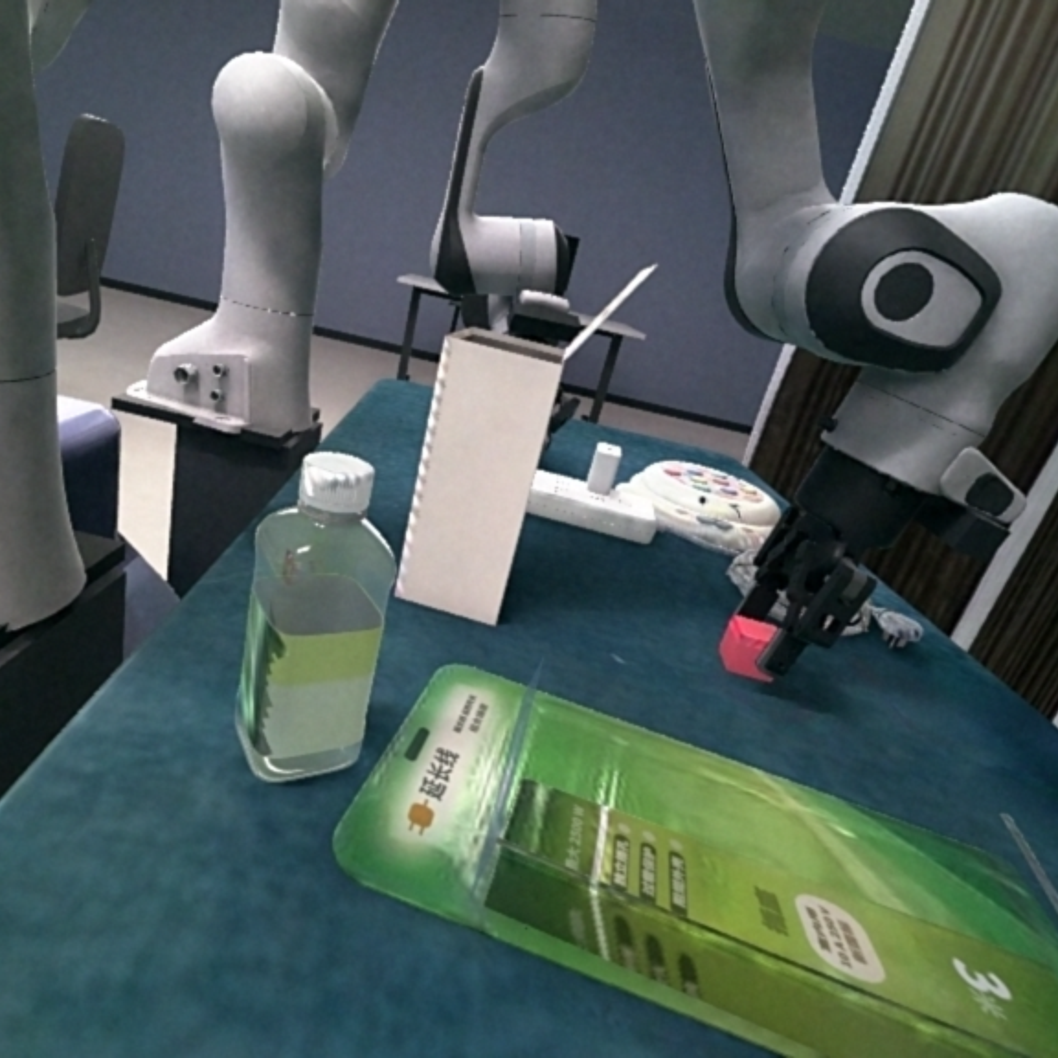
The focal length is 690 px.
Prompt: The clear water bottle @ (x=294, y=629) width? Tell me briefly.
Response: About 6.5cm, judging by the image.

